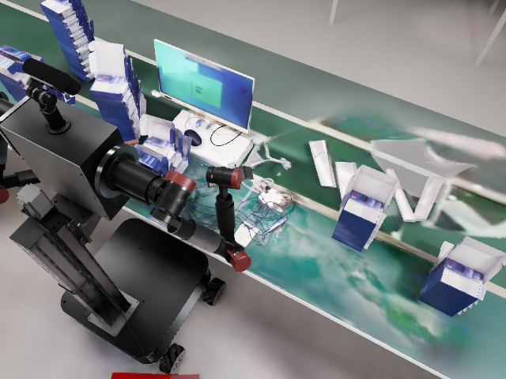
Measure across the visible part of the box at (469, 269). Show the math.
Physical size ≈ 21.0 cm
Edge pixels: (457, 296), (482, 243)
Size in pixels = √((482 - 457)² + (296 - 243)²) = 59 px
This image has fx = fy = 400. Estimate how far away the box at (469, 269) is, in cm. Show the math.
Distance = focal length × physical size / size in pixels = 400 × 21.0 / 59 = 142.4 cm
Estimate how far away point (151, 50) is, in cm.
236.1
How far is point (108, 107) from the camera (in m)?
1.79
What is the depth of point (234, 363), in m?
2.11
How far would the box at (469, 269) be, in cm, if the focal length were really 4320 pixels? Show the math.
Distance = focal length × physical size / size in pixels = 4320 × 21.0 / 59 = 1537.6 cm
